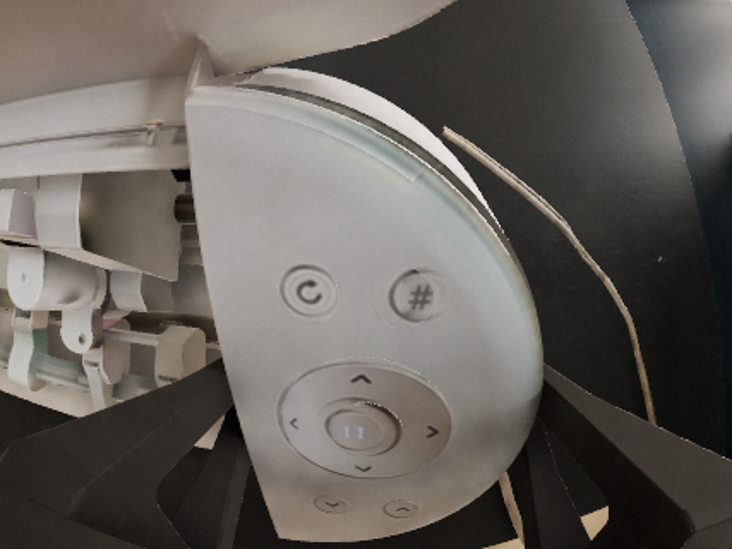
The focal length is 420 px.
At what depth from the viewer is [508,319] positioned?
75 mm

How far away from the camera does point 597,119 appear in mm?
176

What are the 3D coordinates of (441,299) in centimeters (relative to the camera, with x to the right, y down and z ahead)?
(1.3, 0.4, 7.4)

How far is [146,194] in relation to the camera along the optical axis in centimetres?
11.2

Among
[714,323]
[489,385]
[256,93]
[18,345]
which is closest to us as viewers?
[256,93]

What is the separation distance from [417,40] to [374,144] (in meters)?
0.152

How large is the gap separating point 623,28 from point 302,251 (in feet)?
0.745

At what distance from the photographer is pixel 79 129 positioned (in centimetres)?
7.7

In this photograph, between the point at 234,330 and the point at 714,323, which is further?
the point at 714,323

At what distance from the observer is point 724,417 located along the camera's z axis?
0.171m

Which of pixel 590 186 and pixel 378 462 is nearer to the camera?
pixel 378 462

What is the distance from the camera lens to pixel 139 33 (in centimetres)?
6.5

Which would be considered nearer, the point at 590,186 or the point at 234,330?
the point at 234,330

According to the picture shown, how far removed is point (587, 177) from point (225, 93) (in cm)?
17.1

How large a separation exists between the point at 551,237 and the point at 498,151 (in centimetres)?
4.6

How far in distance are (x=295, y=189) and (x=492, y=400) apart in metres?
0.059

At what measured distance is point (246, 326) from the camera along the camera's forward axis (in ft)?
0.264

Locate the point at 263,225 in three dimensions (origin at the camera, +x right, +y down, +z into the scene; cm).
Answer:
(-1.8, -0.8, 7.0)

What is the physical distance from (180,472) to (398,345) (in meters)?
0.167

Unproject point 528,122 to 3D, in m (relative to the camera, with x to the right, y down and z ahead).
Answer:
(0.076, -0.070, 0.178)

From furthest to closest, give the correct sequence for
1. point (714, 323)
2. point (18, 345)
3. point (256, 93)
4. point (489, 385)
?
point (714, 323) → point (18, 345) → point (489, 385) → point (256, 93)

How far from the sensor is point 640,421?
63 millimetres

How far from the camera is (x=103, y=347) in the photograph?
126 mm
